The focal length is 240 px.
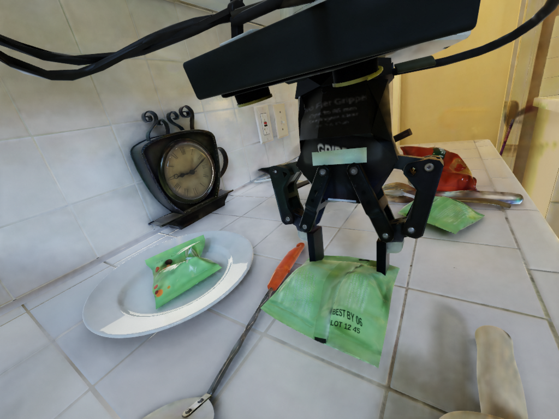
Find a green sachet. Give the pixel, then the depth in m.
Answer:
(344, 307), 0.171 m

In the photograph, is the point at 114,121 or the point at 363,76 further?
the point at 114,121

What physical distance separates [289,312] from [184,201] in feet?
1.317

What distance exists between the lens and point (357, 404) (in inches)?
6.55

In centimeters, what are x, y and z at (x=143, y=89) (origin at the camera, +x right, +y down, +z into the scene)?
(-27.2, -24.1, 47.8)

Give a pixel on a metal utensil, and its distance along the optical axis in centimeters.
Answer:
[480, 194], 39.5 centimeters

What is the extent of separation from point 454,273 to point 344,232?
15.3 centimetres

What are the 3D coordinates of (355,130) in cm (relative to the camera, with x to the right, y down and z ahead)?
(5.2, -5.4, 16.4)

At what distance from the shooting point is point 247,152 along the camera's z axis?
743 millimetres

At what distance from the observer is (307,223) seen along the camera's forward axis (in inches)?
8.86

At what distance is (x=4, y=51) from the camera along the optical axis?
12.83 inches

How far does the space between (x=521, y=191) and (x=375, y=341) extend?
0.449m

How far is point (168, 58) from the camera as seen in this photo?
516 millimetres

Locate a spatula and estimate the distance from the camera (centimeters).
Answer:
[193,407], 17.4 centimeters

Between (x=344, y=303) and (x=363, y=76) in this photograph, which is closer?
(x=363, y=76)

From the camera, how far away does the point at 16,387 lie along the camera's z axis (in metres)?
0.224

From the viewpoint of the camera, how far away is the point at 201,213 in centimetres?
55.1

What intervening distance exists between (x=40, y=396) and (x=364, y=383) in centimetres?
28.0

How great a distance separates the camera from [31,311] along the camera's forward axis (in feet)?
1.086

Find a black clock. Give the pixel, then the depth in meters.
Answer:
[196, 193], 0.529 meters

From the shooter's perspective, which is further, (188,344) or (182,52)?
(182,52)
